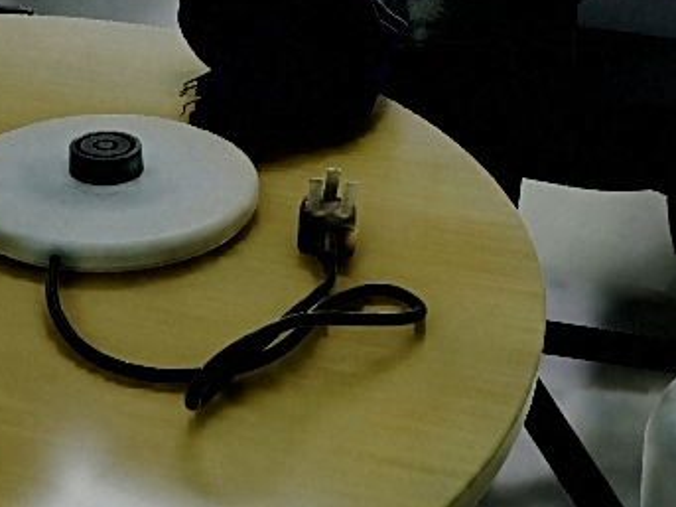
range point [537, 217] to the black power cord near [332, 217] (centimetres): 160.2
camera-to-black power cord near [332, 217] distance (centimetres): 53.9
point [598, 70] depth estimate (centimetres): 125.3
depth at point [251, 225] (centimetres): 56.2
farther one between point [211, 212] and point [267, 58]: point [267, 58]
